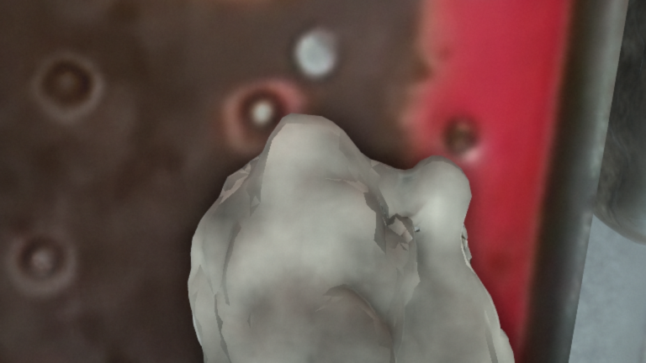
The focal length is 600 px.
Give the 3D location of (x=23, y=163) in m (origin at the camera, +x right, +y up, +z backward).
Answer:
(-0.069, 0.004, -0.138)

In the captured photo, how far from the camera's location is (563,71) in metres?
0.134

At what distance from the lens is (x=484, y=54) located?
0.137 metres

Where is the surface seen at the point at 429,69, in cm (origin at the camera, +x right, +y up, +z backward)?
(2.4, 2.6, -13.7)

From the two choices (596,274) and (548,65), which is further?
(596,274)

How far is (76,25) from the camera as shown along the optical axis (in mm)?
138

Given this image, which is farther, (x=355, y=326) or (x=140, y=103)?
(x=140, y=103)

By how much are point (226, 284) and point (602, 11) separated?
0.329 feet

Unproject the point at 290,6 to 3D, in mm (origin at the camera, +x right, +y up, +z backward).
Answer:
(-7, 41, -138)

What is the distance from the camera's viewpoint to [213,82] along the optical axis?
0.452ft

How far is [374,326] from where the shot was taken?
10.9 centimetres

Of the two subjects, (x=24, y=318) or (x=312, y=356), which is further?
(x=24, y=318)

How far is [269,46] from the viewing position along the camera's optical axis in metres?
0.138

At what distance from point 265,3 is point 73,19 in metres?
0.045

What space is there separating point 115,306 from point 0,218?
34mm

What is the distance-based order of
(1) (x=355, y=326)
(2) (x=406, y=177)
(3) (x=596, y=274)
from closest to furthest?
(1) (x=355, y=326) < (2) (x=406, y=177) < (3) (x=596, y=274)

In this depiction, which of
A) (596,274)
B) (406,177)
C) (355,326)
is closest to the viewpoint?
(355,326)

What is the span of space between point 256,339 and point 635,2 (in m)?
0.406

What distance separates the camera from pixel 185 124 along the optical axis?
13.8 cm

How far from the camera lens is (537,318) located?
133mm

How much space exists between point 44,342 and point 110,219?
32mm

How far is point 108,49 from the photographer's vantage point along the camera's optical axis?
0.453 ft

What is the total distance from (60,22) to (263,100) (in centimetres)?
5.1
